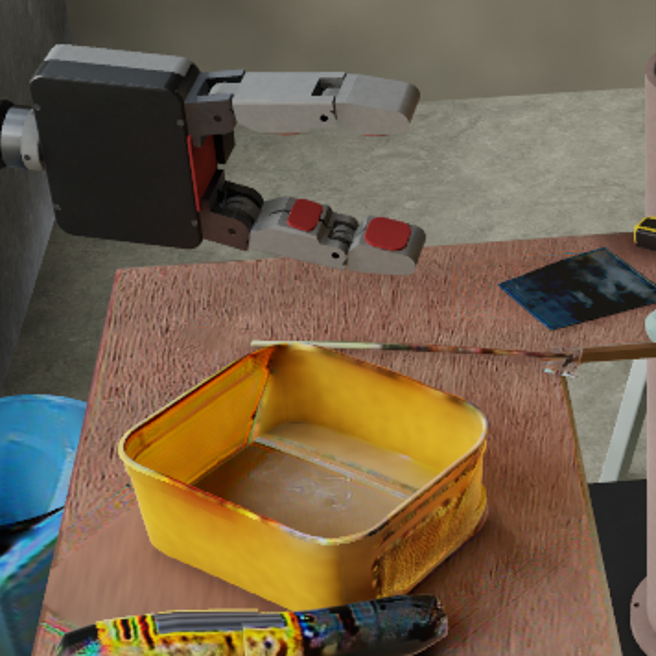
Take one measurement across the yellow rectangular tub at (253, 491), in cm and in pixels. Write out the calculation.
Actual size ≈ 21.2 cm
Edges: (151, 415), (467, 539)
Size in pixels = √((467 − 151)² + (539 − 415)²) = 339 px
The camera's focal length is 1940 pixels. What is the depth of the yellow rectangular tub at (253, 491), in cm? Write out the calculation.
Distance from the camera = focal length × actual size / size in pixels = 1940 × 21.2 / 339 = 121.3 cm
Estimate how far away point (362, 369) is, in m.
1.250
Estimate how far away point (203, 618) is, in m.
1.064
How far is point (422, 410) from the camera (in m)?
1.227
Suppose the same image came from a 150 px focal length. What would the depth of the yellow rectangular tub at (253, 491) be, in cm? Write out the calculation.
Distance from the camera = focal length × actual size / size in pixels = 150 × 21.2 / 339 = 9.4 cm
